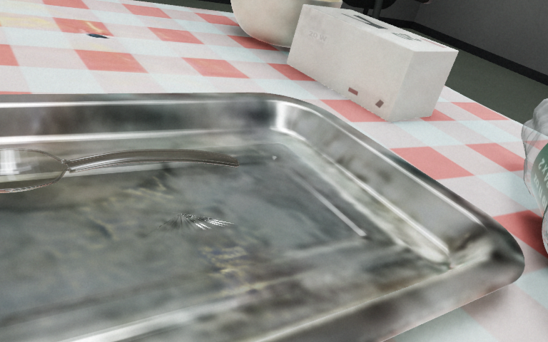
The estimated depth of the small white box seen at (375, 60) from the camera is 37 centimeters.
Seen from the camera, pixel (416, 207) lies at a depth of 24 centimeters.
Pixel (345, 240) appears at a camera distance of 21 centimeters.
Relative to the camera, pixel (48, 278) sits at a depth of 15 centimeters.
Comparing pixel (150, 113) and pixel (177, 335), the more distant object is pixel (150, 113).
The z-distance from the camera to pixel (38, 210) is 17 centimeters.
The camera sees pixel (491, 261) at a depth of 19 centimeters.
